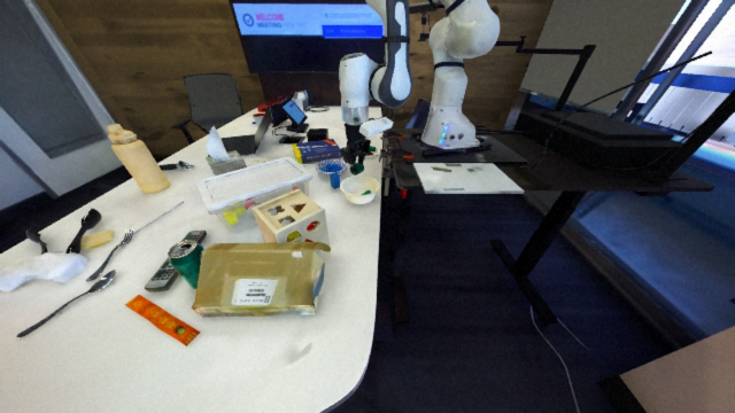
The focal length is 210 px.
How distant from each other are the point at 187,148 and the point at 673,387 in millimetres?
2400

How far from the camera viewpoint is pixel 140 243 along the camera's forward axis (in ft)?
2.156

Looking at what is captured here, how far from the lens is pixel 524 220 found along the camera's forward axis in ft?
6.304

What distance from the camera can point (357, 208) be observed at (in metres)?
0.812

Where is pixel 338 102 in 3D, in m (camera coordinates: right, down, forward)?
(-0.293, -1.041, 2.138)

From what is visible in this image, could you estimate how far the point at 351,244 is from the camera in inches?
26.08

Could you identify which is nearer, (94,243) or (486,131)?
(94,243)

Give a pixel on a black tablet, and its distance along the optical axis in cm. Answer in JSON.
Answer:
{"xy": [288, 108], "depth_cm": 144.2}

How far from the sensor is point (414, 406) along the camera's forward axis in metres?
0.922

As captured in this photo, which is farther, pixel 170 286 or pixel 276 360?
pixel 170 286

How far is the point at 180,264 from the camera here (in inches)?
18.54

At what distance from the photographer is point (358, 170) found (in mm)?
793

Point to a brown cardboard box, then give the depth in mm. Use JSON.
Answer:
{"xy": [252, 271], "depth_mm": 475}

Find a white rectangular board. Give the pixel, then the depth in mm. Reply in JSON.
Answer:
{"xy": [443, 184], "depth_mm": 652}

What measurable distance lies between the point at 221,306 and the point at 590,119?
4.776ft

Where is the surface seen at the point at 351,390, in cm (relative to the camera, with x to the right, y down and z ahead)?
(-2.8, 33.2, 38.5)

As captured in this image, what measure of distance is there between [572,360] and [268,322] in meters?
1.467

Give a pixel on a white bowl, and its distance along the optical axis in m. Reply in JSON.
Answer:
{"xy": [356, 188], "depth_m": 0.902}

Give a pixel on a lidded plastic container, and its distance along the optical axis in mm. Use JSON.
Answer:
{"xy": [216, 197], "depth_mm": 649}

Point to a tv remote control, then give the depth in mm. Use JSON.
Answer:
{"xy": [161, 282], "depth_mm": 526}

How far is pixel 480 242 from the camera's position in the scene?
1.701 meters

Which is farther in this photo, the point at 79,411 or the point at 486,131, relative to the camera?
the point at 486,131

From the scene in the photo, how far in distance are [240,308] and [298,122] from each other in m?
1.284
